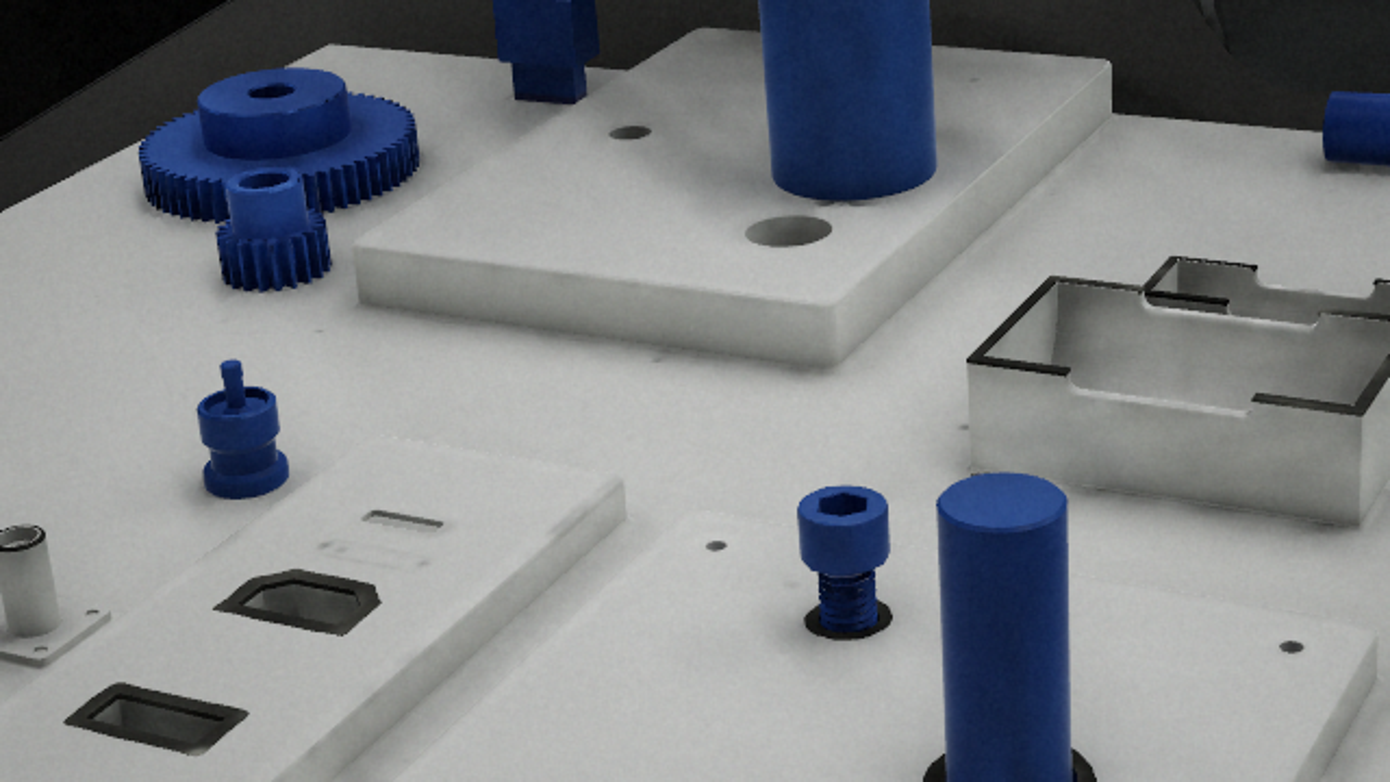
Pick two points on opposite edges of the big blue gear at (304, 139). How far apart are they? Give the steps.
Actual size ≈ 6.2 cm
Endpoints: (139, 155), (416, 129)
Size in the image = √((416 − 139)² + (155 − 129)²) = 278 px
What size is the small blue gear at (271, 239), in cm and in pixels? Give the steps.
Actual size ≈ 2.7 cm
Endpoints: (262, 167), (279, 291)
Size in the image = √((279 − 262)² + (291 − 167)²) = 125 px
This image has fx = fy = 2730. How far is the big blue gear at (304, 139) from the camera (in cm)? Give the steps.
Depth = focal length × actual size / size in the image = 2730 × 6.2 / 278 = 60.9 cm
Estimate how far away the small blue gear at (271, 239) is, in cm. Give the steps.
Depth = focal length × actual size / size in the image = 2730 × 2.7 / 125 = 59.0 cm
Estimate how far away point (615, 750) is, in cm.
36.7
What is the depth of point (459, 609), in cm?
40.7
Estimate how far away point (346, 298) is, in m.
0.549
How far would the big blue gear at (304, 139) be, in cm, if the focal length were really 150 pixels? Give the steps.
Depth = focal length × actual size / size in the image = 150 × 6.2 / 278 = 3.3 cm
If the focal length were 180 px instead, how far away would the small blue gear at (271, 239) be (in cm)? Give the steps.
Depth = focal length × actual size / size in the image = 180 × 2.7 / 125 = 3.9 cm
